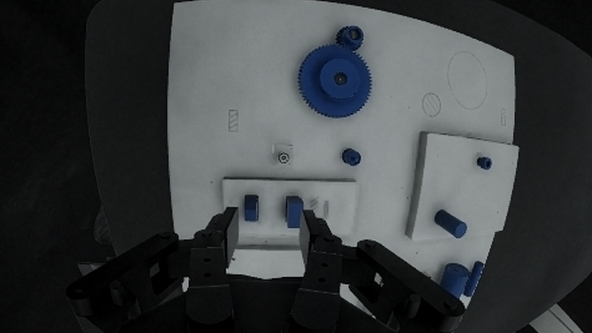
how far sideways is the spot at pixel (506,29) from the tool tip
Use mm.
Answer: 295 mm to the right
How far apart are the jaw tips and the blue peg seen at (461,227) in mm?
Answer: 173 mm
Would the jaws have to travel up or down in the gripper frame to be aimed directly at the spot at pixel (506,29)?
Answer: Up
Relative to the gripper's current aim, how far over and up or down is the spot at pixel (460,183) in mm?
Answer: 189 mm to the right, then 9 mm up
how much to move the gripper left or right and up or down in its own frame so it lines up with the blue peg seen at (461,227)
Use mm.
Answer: 170 mm to the right, then 22 mm down
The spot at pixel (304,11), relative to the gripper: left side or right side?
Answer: Right
